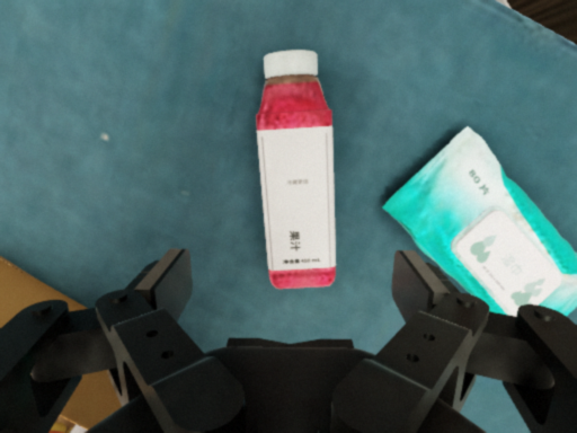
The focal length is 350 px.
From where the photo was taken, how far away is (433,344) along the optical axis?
7.5 cm

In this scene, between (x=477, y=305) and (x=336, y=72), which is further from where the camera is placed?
(x=336, y=72)

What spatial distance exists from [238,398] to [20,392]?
5.5 cm

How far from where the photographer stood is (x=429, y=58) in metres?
0.29

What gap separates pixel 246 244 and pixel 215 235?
30 millimetres

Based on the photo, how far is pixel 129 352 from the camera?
7.2cm

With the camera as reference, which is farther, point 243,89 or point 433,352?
point 243,89

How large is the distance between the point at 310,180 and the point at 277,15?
139 millimetres

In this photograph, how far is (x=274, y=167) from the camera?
9.99 inches

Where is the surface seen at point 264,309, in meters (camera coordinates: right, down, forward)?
(-0.025, 0.094, 0.353)

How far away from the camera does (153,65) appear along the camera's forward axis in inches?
11.39

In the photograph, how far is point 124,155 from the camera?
31.0 cm

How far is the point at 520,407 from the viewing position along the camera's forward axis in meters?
0.09

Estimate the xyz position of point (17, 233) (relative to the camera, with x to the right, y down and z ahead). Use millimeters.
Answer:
(-258, 17, 332)

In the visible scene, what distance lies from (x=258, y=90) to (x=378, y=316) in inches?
9.68

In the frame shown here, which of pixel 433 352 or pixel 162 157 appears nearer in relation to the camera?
pixel 433 352

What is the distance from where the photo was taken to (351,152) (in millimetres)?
309
